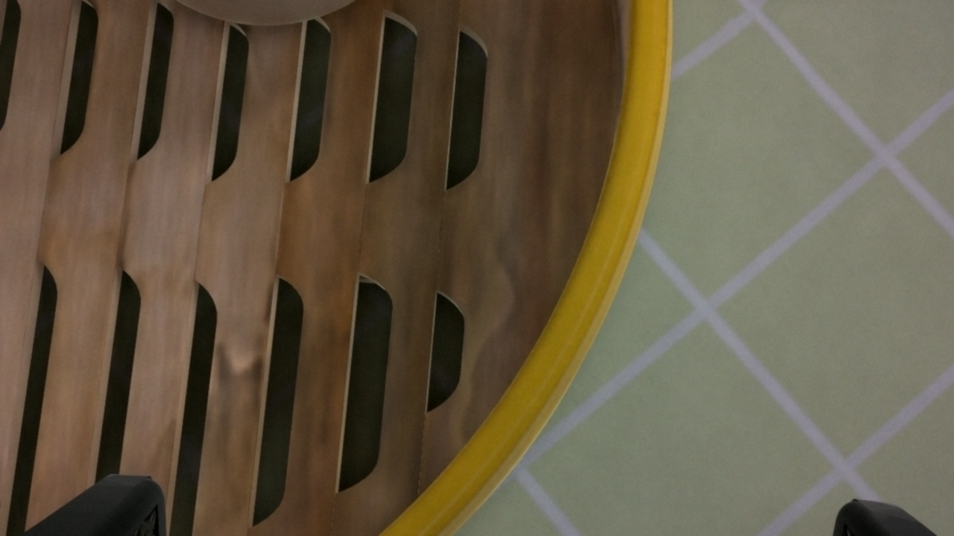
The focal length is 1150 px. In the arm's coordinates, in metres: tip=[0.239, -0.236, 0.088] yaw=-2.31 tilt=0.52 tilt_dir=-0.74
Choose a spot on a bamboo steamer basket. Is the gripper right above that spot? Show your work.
Bamboo steamer basket: at (561, 215)
Spot straight below the gripper: (498, 514)
Offset right in the picture: about 0.009 m
Offset up in the picture: about 0.053 m
Picture right, in the arm's axes = (cos(yaw), sin(yaw)) = (cos(-2.31), sin(-2.31)) = (-0.674, -0.739)
Picture up, in the arm's axes = (-sin(yaw), cos(yaw)) = (0.739, -0.674)
Move = offset right * picture right + offset up * picture up = 0.009 * (-0.674, -0.739) + 0.053 * (0.739, -0.674) = (0.033, -0.042) m
Target = tip + move = (0.239, -0.236) + (0.033, -0.042) = (0.272, -0.278) m
Length of the move = sqrt(0.033^2 + (-0.042)^2) = 0.053 m
Lined up (within 0.02 m)? 0.053 >= 0.02, so no
